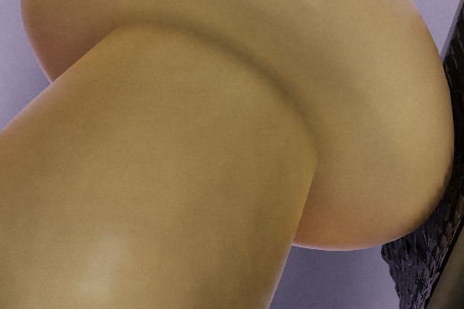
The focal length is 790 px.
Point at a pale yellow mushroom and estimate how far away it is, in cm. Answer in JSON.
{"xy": [241, 124], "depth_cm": 9.3}
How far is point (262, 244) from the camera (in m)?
0.09
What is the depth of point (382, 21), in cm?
8.7
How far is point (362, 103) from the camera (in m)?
0.09
